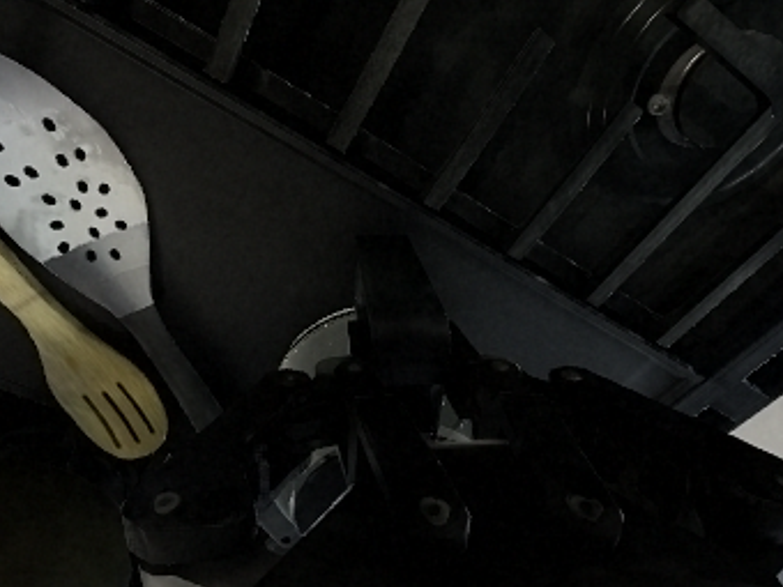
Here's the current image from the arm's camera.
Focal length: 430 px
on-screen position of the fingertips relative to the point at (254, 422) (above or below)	above
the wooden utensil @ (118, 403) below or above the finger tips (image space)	below
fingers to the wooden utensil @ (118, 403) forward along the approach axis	84 mm
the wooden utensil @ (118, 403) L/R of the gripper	left
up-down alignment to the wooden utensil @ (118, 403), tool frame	down: 78 mm
